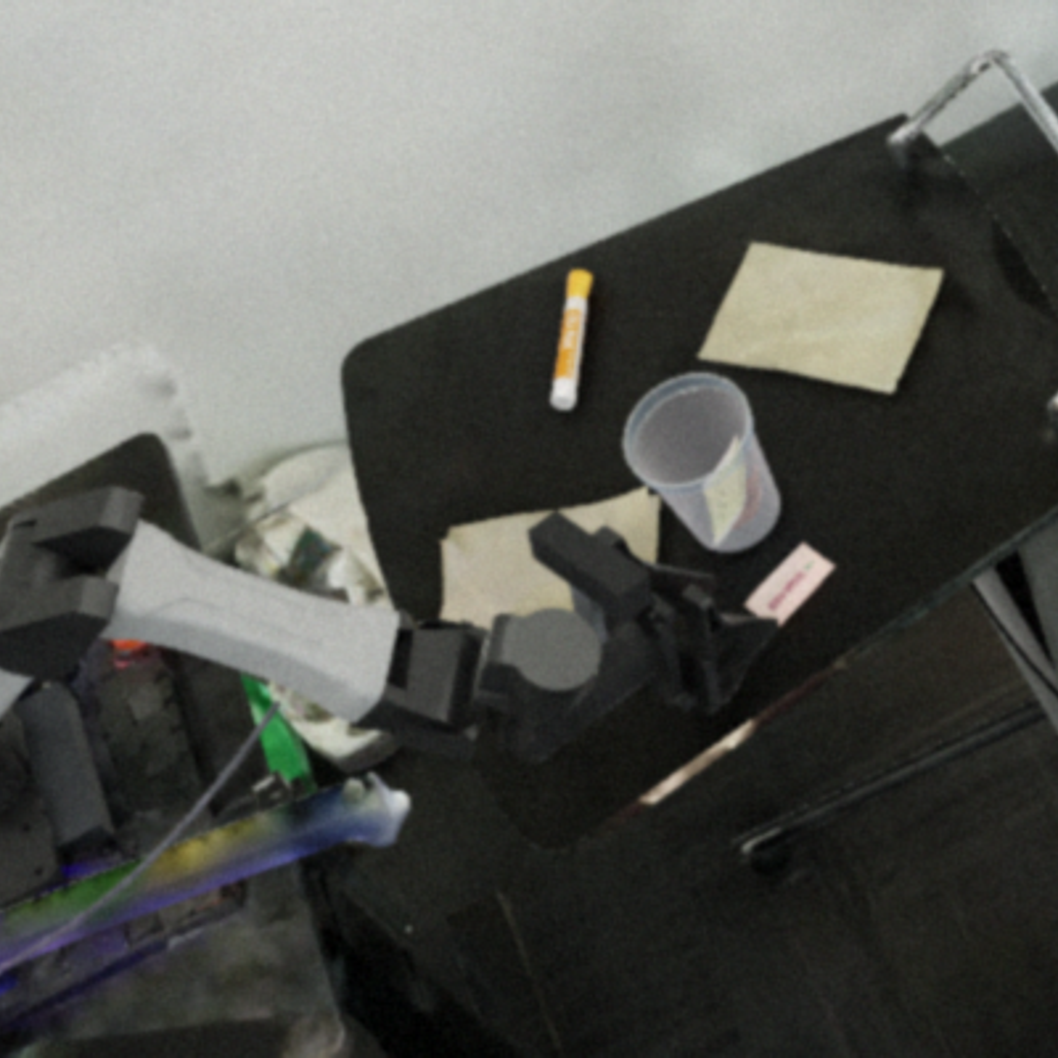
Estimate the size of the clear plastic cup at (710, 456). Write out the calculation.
Real size ≈ 13.2 cm
Opposite edges: (650, 391), (774, 524)
Size in pixels = √((774 − 650)² + (524 − 391)²) = 182 px
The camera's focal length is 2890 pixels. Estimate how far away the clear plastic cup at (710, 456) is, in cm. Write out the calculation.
Depth = focal length × real size / size in pixels = 2890 × 13.2 / 182 = 209.6 cm
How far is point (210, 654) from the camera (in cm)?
182.9
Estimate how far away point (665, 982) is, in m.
3.030
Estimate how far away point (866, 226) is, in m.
2.173
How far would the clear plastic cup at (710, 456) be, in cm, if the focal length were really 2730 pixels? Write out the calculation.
Depth = focal length × real size / size in pixels = 2730 × 13.2 / 182 = 198.0 cm
